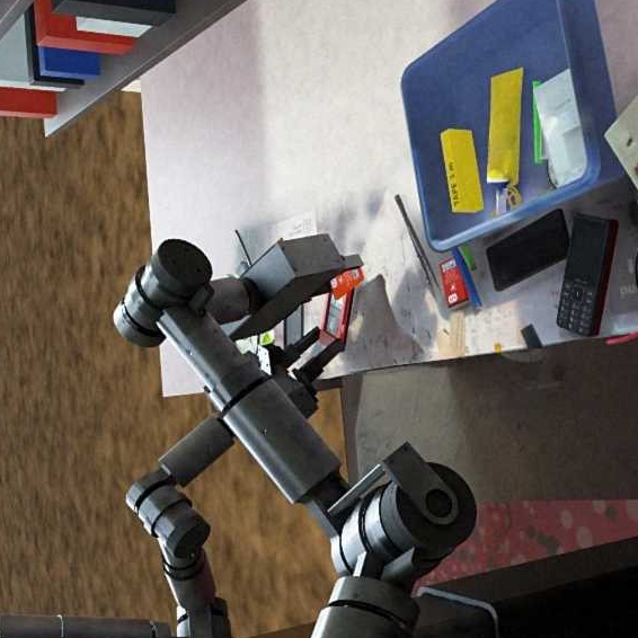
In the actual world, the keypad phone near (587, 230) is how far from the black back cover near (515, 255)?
4.2 inches

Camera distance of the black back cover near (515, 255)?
41.1 inches

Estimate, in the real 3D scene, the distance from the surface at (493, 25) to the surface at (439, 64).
3.6 inches

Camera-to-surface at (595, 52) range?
36.5 inches

